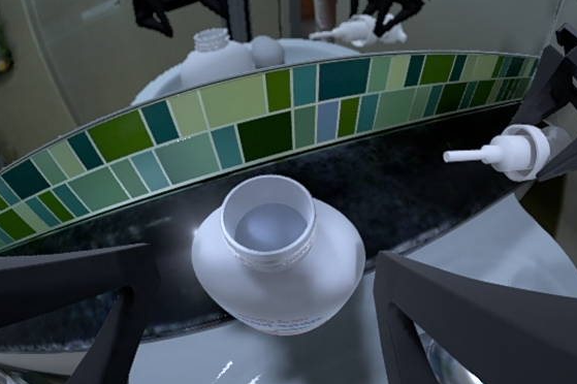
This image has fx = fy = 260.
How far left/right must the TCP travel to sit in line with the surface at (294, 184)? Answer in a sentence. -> The horizontal offset in the image from the tool tip to the surface at (294, 184) is 0.9 cm right.
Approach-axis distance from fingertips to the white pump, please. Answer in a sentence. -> The white pump lies ahead of the gripper tips, along the gripper axis, by 7.7 cm.
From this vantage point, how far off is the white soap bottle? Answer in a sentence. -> The picture puts the white soap bottle at a depth of 8.2 cm.
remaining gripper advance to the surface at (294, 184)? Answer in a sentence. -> Along the tool axis, the surface at (294, 184) sits beyond the tool tip by 3.6 cm.
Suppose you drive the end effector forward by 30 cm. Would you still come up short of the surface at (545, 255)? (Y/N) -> N.
